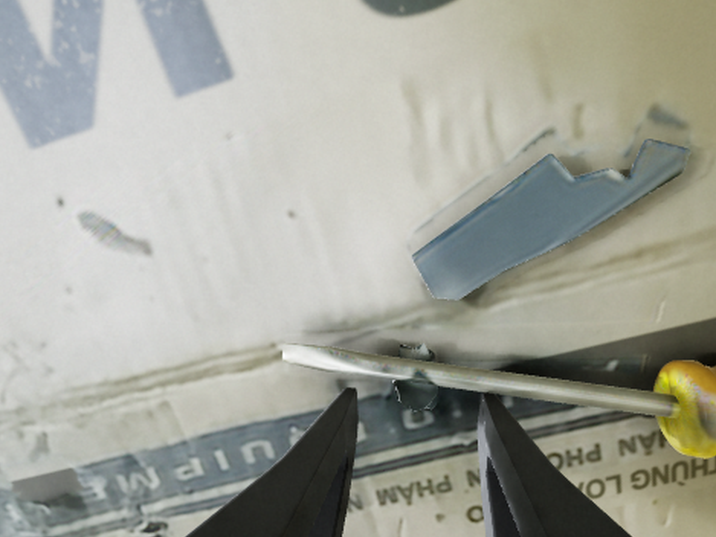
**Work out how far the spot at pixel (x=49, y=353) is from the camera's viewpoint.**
Around 126 millimetres

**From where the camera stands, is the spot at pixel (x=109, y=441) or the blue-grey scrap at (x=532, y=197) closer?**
The blue-grey scrap at (x=532, y=197)

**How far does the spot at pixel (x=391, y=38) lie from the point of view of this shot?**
Around 89 millimetres

